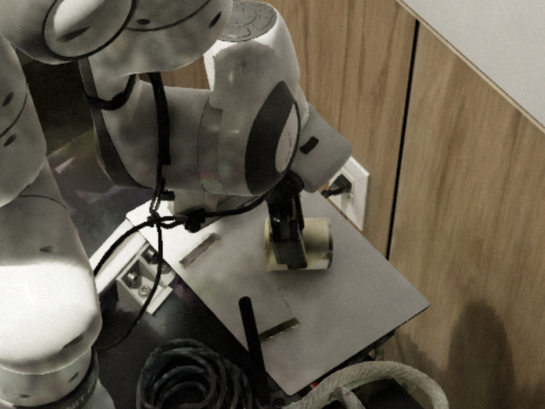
the grey cable coil at (155, 361) distance to camera: 1.64 metres
camera depth of point (532, 369): 2.15 metres
distance from camera to point (317, 324): 1.65 metres
dist point (477, 269) to the grey cable coil at (155, 361): 0.65 metres
point (477, 269) rearward offset from point (206, 179): 0.75 metres
range to point (485, 81): 1.87 metres
point (222, 115) camera range: 1.37 metres
